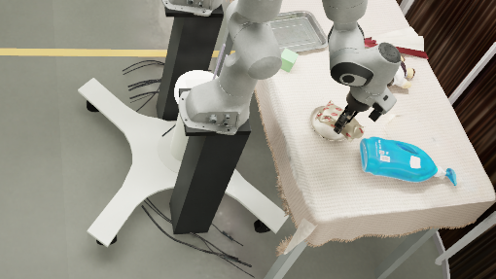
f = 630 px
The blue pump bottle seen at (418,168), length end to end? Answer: Somewhere around 0.24 m.
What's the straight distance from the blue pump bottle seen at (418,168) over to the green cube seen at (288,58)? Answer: I get 0.54 m.
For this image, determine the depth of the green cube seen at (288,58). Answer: Maybe 2.11 m.
